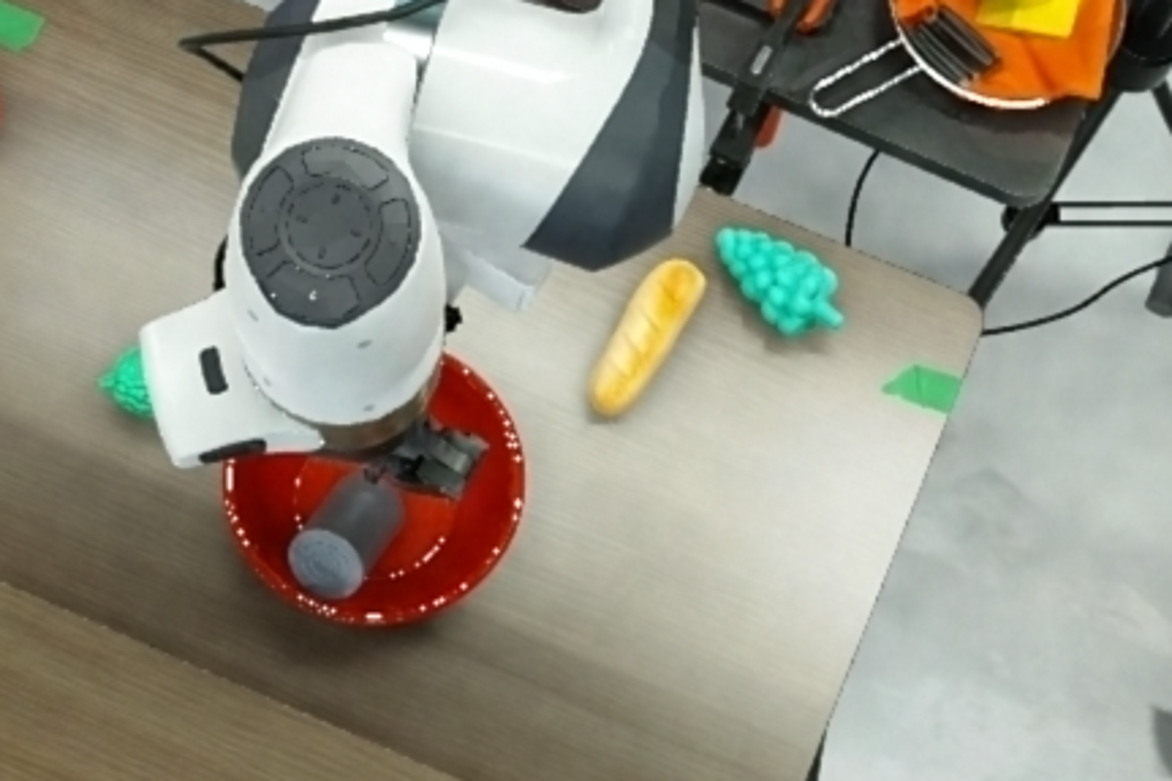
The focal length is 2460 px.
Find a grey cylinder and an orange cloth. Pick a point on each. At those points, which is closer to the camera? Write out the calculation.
Grey cylinder: pixel (352, 551), depth ≈ 127.0 cm
Orange cloth: pixel (1075, 66), depth ≈ 139.8 cm
Depths: 127.0 < 139.8
Answer: grey cylinder
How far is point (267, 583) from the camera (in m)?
1.28
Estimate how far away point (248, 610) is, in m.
1.33
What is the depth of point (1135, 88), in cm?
175.2
